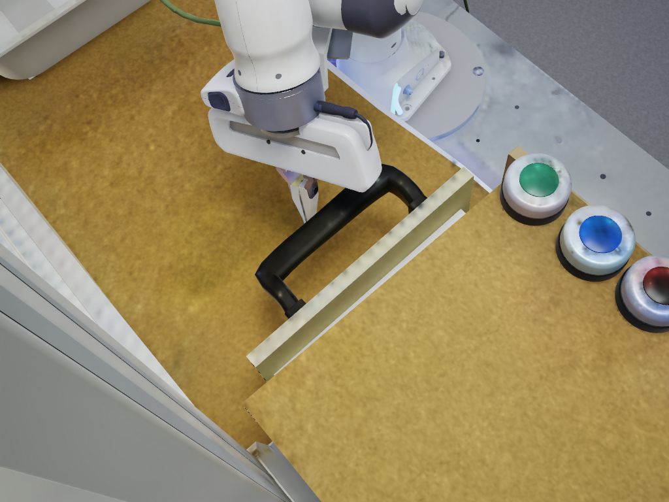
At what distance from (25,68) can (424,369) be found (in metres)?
0.825

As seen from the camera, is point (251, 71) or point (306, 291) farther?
point (306, 291)

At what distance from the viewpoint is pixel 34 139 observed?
113.9cm

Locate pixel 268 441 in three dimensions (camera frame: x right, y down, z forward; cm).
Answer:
(-8.3, 23.9, 92.7)

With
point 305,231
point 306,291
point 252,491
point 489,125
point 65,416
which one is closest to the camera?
point 65,416

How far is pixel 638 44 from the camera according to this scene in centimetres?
232.7

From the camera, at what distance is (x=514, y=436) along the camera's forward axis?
2.260 ft

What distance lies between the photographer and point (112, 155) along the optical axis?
111.6cm

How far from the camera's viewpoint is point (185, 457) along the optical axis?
36.2cm

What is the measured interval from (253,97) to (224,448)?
1.181ft

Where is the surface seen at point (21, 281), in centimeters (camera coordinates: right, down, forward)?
(-10.7, 1.0, 25.4)

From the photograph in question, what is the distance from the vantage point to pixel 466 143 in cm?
130.2

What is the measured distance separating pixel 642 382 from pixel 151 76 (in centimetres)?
84.9

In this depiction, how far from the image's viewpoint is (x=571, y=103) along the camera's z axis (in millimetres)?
1318

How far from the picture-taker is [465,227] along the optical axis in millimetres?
781

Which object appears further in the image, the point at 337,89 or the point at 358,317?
the point at 337,89

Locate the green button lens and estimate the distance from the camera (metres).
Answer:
[542, 184], 0.750 metres

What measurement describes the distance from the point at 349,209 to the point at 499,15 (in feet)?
5.849

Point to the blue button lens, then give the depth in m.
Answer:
(595, 227), 0.725 m
